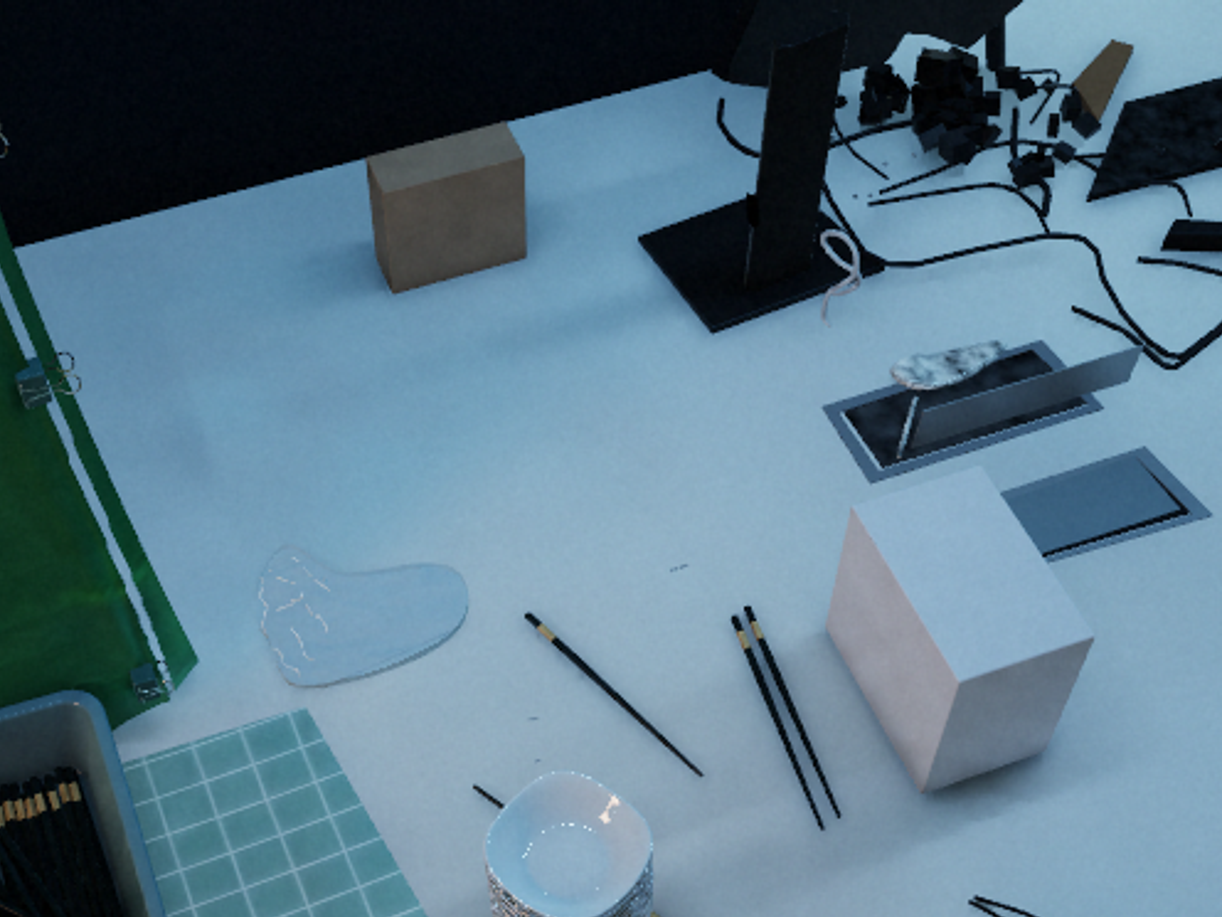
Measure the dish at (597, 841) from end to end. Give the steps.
True size ≈ 12.7 cm
Endpoints: (515, 795), (620, 900)
Apparent size = sqrt((620 - 515)^2 + (900 - 795)^2) = 148 px
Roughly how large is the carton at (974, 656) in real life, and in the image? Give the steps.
True size ≈ 28.1 cm
Endpoints: (882, 495), (1031, 756)
Apparent size = sqrt((1031 - 882)^2 + (756 - 495)^2) = 301 px
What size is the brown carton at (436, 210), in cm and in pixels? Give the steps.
True size ≈ 17.1 cm
Endpoints: (372, 227), (524, 188)
Apparent size = sqrt((524 - 372)^2 + (227 - 188)^2) = 157 px
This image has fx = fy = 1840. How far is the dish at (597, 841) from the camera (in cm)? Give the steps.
Depth = focal length * true size / apparent size = 1840 * 12.7 / 148 = 157.9 cm
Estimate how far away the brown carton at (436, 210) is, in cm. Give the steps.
Depth = focal length * true size / apparent size = 1840 * 17.1 / 157 = 200.4 cm
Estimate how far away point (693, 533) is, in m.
1.850
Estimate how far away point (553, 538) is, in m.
1.848
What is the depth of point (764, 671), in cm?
175.3
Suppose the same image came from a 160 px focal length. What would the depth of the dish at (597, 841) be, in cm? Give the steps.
Depth = focal length * true size / apparent size = 160 * 12.7 / 148 = 13.7 cm
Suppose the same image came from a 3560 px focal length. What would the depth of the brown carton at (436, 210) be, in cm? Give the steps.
Depth = focal length * true size / apparent size = 3560 * 17.1 / 157 = 387.7 cm
